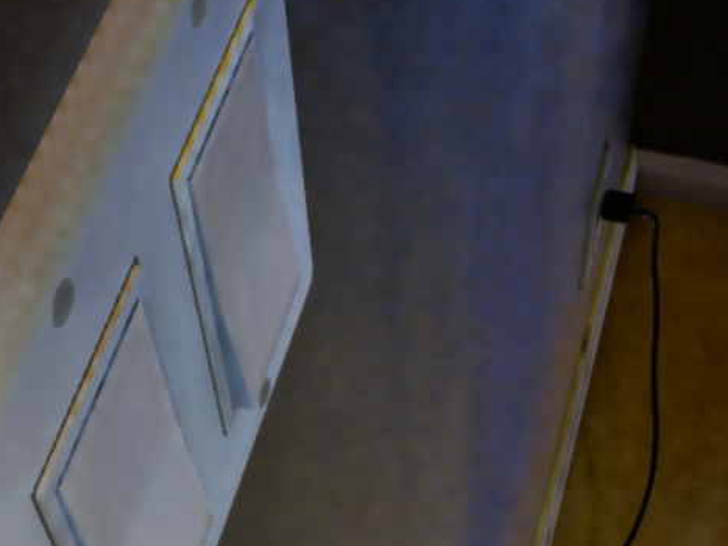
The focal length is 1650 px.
Question: camera to point (38, 205) distance pls
(Unit: centimeters)
Answer: 18 centimetres

Question: is point (0, 524) closer than 36 centimetres to the camera
Answer: Yes

Question: Now determine: point (134, 52) or point (181, 400), which is farther from the camera?
Answer: Point (181, 400)

Question: Estimate depth: point (178, 70). (Unit: centimeters)
Answer: 20 centimetres

Question: What's the camera depth reading for point (610, 365)? (Unit: centimeters)
Answer: 159 centimetres

Question: Is point (180, 91) less than 9.9 centimetres out from the lens?
Answer: No

Question: I'm wondering how far point (38, 205) is from point (180, 91). (Unit: centimeters)
Answer: 3 centimetres

